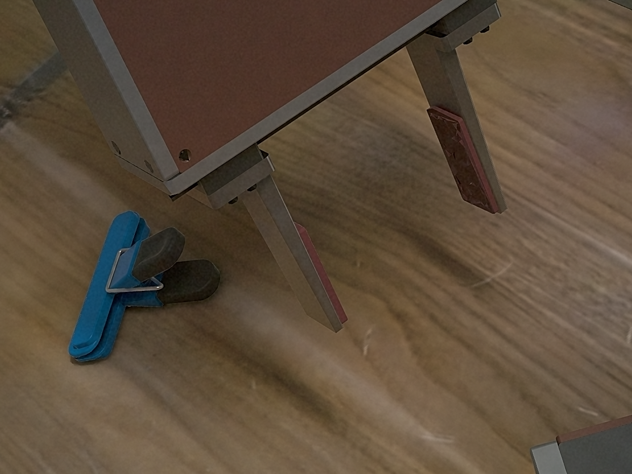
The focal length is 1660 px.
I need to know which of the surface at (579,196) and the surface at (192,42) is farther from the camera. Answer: surface at (579,196)
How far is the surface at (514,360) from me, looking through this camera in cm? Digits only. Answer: 65.9
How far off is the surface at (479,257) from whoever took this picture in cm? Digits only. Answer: 70.0
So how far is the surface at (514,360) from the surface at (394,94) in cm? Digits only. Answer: 17.6
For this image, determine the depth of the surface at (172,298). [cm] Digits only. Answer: 74.8
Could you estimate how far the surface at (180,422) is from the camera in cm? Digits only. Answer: 70.6
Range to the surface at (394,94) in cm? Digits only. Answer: 78.5
